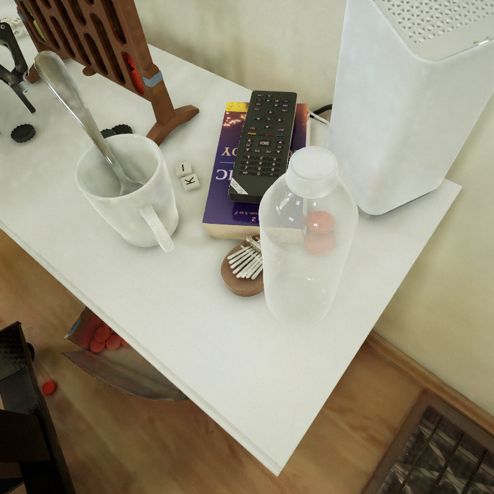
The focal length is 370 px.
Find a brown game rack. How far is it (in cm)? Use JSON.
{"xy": [86, 33], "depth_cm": 46.0}
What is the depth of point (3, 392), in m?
0.821
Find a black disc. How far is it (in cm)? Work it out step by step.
Location: (27, 130)
Edge pixels: (11, 137), (35, 129)
Apparent size = sqrt((35 - 11)^2 + (137 - 129)^2) = 25 px
Physical size ≈ 3.4 cm
Depth = focal length * physical size / apparent size = 370 * 3.4 / 25 = 50.3 cm
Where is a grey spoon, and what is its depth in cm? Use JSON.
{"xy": [55, 73], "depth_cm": 32.4}
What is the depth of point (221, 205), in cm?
40.0
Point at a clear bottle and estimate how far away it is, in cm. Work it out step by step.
Location: (314, 256)
Edge pixels: (261, 247), (347, 255)
Apparent size = sqrt((347 - 261)^2 + (255 - 247)^2) = 86 px
Physical size ≈ 5.7 cm
Depth = focal length * physical size / apparent size = 370 * 5.7 / 86 = 24.5 cm
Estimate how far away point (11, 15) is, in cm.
69.0
